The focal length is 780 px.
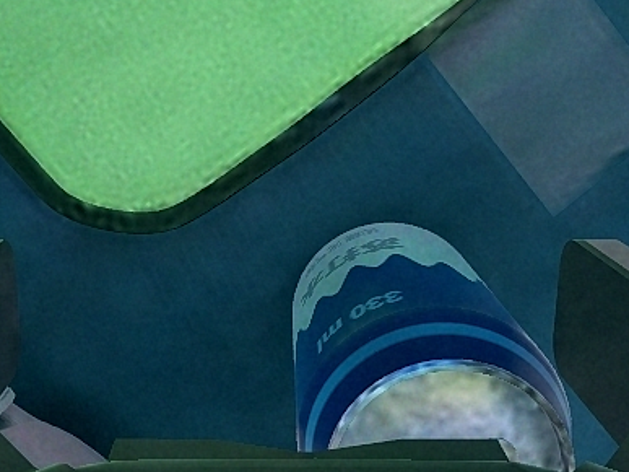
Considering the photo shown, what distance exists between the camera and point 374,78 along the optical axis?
262 mm

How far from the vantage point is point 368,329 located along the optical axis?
18.3 centimetres

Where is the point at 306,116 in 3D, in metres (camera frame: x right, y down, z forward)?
(-0.003, -0.041, 0.265)

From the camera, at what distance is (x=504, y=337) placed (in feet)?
0.594

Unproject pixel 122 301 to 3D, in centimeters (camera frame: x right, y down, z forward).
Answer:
(-7.0, 2.4, 28.1)

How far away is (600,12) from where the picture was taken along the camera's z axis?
0.864 feet

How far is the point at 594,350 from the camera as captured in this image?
0.369ft

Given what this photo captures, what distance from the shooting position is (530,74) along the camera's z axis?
26.7 cm

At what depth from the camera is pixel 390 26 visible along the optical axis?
0.259 m

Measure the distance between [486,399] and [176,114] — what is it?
0.145 meters

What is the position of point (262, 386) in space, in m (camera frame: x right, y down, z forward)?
(-0.020, 0.056, 0.292)

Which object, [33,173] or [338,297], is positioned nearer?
[338,297]

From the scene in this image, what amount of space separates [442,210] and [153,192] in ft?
0.335

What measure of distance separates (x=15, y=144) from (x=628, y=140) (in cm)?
21.1

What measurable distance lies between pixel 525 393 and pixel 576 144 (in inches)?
5.06

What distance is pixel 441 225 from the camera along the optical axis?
27.9 centimetres

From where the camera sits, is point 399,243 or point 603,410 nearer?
point 603,410

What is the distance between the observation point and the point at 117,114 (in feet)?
0.859

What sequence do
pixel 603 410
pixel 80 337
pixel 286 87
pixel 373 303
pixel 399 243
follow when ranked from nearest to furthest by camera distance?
pixel 603 410 < pixel 373 303 < pixel 399 243 < pixel 286 87 < pixel 80 337

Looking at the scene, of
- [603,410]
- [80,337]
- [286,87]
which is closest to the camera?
[603,410]

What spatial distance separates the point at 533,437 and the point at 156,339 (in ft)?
0.502

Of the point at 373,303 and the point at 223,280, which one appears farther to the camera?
the point at 223,280

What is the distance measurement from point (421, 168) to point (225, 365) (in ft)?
0.333
